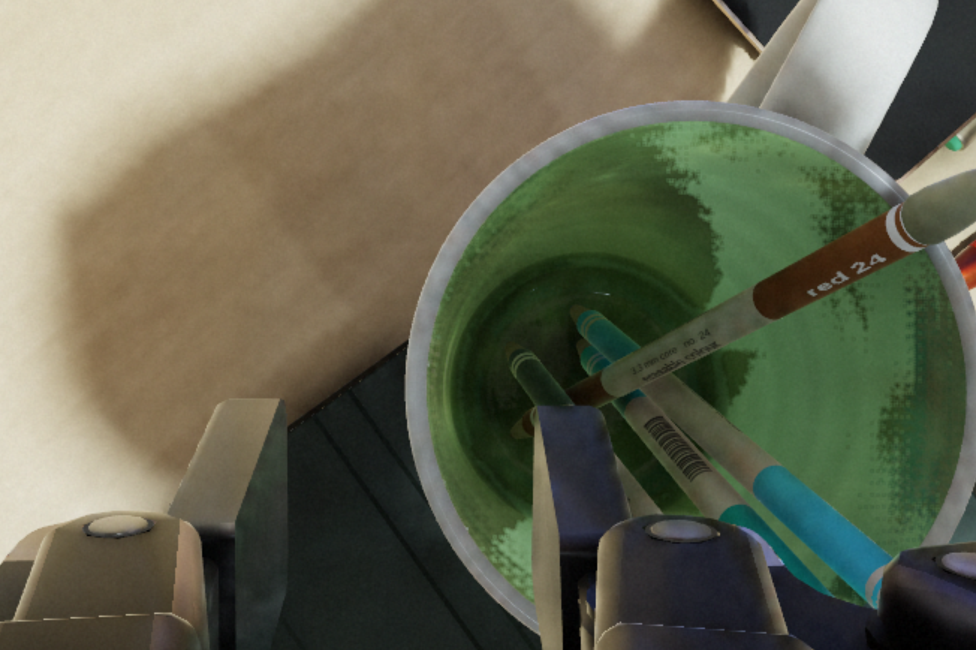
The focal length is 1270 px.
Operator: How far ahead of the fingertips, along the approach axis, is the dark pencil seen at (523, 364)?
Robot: Depth-wise, along the approach, the dark pencil seen at (523, 364) lies in front of the fingers by 155 mm.
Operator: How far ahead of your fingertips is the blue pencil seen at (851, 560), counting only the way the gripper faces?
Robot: Looking down the gripper's axis, the fingertips are behind the blue pencil seen at (851, 560) by 36 mm.
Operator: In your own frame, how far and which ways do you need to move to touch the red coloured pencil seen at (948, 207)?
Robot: The move that takes the tool tip to the red coloured pencil seen at (948, 207), in its own frame, is 70 mm right, 28 mm up and 34 mm forward.
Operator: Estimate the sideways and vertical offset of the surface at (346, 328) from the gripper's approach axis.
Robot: To line the gripper up with the surface at (346, 328) in its own frame, it should move 21 mm left and 29 mm down.
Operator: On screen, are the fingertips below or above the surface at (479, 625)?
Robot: The fingertips appear above the surface at (479, 625) in the image.
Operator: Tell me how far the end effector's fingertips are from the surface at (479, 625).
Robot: The surface at (479, 625) lies roughly 198 mm from the fingertips.
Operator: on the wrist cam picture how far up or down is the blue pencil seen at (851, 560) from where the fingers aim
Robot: In the end effector frame, the vertical misalignment between the approach axis and the blue pencil seen at (851, 560) is 22 mm down.
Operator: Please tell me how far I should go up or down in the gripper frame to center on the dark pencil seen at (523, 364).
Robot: The TCP, moving up or down in the gripper's frame to center on the dark pencil seen at (523, 364), needs to go 26 mm down.
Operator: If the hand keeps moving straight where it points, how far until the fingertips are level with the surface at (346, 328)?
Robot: For the fingertips to be even with the surface at (346, 328), the arm must advance 205 mm.
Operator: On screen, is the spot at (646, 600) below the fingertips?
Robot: Yes.
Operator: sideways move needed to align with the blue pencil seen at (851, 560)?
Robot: For the fingers to line up with the blue pencil seen at (851, 560), the hand should shift 61 mm right.
